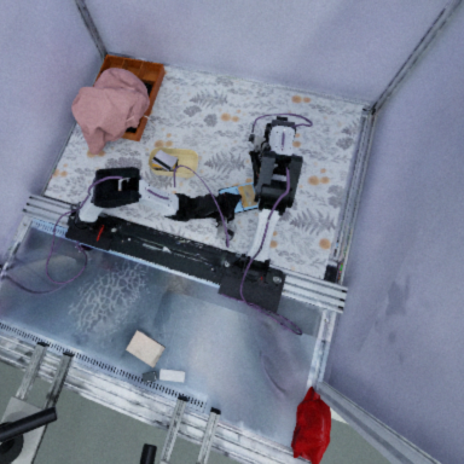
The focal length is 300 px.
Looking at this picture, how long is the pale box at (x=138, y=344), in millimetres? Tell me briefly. It's 112 millimeters long.
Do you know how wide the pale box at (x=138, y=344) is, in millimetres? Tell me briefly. Around 75 millimeters across.
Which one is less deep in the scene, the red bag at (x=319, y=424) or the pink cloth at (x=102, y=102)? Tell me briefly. That's the red bag.
